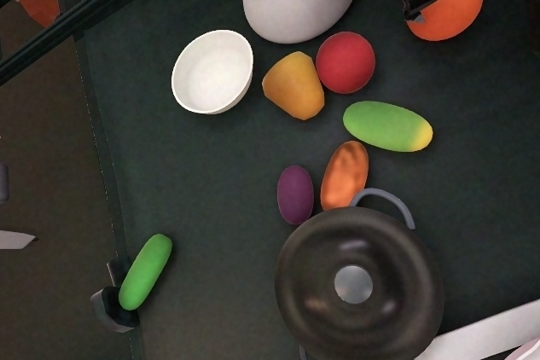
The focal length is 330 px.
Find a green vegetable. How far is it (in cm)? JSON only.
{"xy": [402, 121], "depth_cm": 27.4}
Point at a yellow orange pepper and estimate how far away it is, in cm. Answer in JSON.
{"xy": [304, 101], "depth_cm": 30.9}
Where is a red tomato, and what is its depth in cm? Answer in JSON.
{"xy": [341, 66], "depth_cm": 29.3}
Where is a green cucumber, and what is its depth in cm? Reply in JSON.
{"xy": [139, 271], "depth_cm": 34.5}
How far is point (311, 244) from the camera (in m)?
0.249
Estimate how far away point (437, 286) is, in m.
0.221
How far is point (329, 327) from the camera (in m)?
0.230
